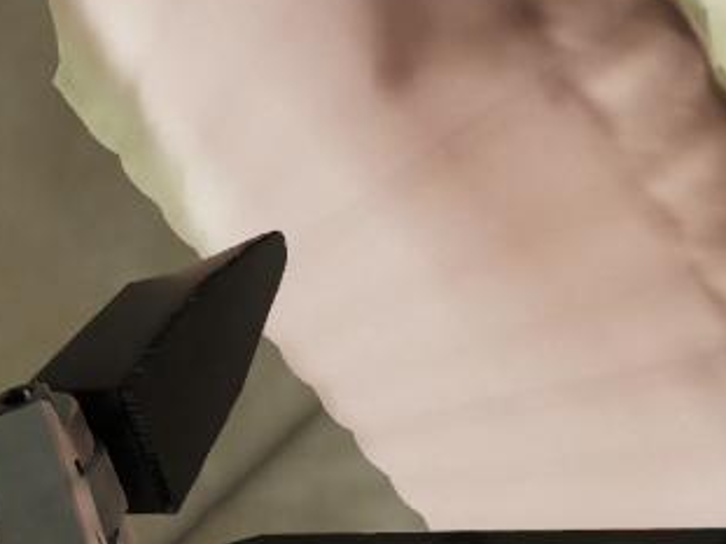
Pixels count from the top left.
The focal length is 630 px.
Find which of the surface at x=570, y=122 and the surface at x=106, y=314 lies farther from the camera.

the surface at x=570, y=122

does the surface at x=710, y=377 sit closer to the lens than the surface at x=346, y=458 does
True or false?

true

The surface at x=570, y=122 from the surface at x=363, y=15, distance?

0.057 m

